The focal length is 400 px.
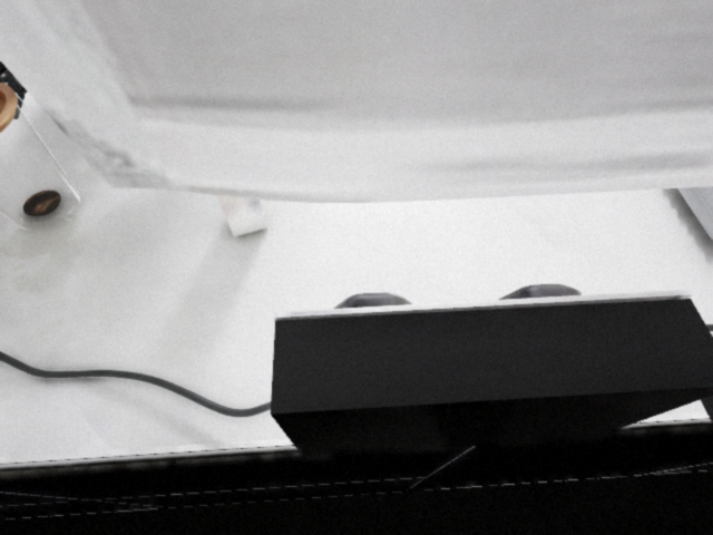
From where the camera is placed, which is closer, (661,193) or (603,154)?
(603,154)

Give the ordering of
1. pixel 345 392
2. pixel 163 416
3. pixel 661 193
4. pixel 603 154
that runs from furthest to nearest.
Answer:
pixel 661 193
pixel 163 416
pixel 345 392
pixel 603 154

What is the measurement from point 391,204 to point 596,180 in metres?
0.408

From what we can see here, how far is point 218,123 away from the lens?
0.074 meters

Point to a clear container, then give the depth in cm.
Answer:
[22,167], 40.1 cm

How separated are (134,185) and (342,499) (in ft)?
3.948

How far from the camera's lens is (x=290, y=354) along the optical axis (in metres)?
0.127

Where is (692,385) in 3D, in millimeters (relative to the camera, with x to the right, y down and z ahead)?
(103, 36, 122)

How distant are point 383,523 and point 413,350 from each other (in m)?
1.152

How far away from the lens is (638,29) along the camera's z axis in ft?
0.199

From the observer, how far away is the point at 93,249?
0.453 m

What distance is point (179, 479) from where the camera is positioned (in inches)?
19.99

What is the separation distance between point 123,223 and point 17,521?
1135 mm

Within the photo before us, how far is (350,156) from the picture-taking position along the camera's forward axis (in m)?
0.079

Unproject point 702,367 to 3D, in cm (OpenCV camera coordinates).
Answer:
(10.8, 3.1, 12.5)

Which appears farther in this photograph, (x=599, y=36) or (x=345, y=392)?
(x=345, y=392)

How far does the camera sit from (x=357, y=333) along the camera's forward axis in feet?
0.429

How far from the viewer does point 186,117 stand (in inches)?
2.89
